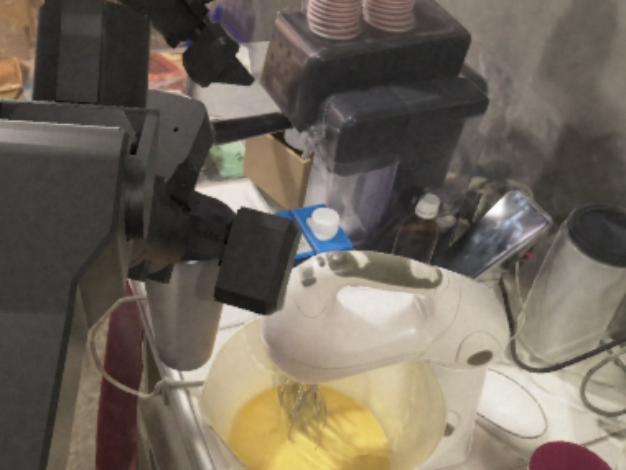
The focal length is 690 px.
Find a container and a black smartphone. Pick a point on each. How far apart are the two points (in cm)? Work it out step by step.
Container: at (580, 317), depth ≈ 86.6 cm
Black smartphone: at (476, 258), depth ≈ 91.2 cm
Offset in the image plane ≈ 13.8 cm
Depth offset = 91.2 − 86.6 = 4.6 cm
Straight-line distance = √(offset in the image plane² + depth offset²) = √(13.8² + 4.6²) = 14.5 cm
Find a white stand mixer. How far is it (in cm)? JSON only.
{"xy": [448, 329], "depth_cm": 63.7}
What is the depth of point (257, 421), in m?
0.743
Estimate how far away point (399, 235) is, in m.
0.955
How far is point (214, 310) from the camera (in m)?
0.538
